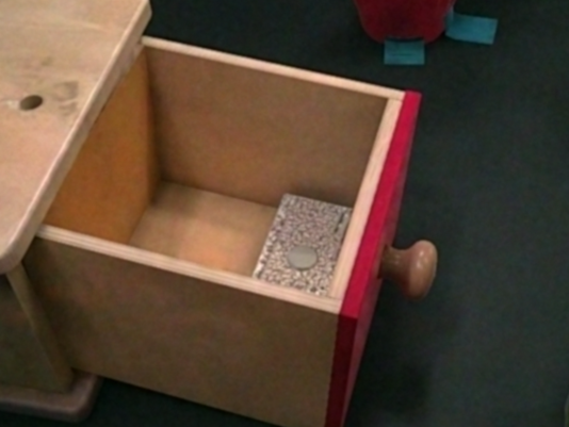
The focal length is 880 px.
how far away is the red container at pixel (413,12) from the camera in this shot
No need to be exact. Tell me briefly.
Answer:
Its depth is about 0.49 m.
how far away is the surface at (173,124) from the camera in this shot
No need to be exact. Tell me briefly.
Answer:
Its depth is about 0.40 m.
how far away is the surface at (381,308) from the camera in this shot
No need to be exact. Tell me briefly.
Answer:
Its depth is about 0.39 m.
